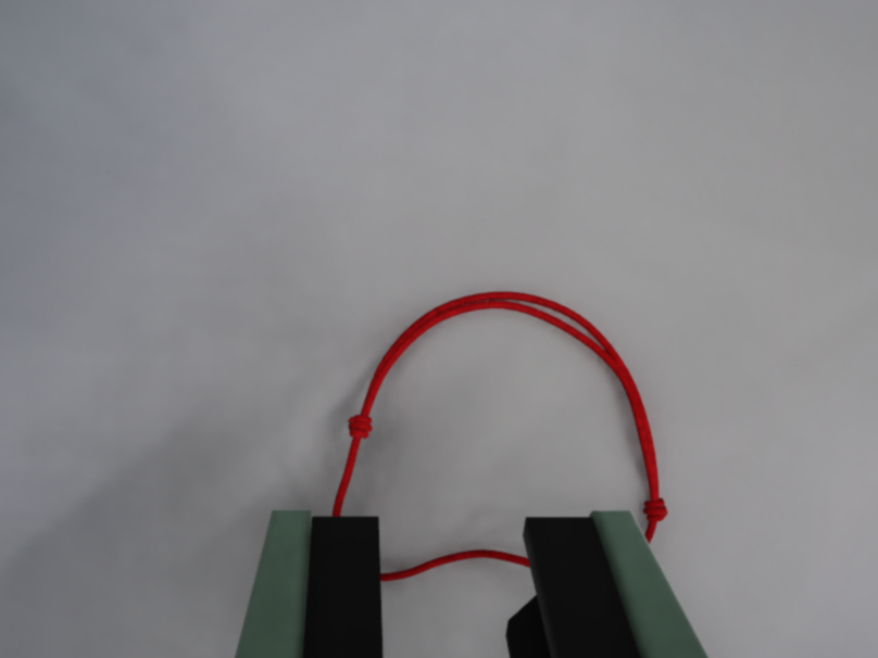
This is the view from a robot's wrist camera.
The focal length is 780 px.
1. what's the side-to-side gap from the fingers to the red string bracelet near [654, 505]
39 millimeters right
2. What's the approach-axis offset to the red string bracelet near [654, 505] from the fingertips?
34 millimeters
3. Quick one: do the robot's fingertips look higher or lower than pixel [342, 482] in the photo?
lower
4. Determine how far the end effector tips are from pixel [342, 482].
34 millimeters
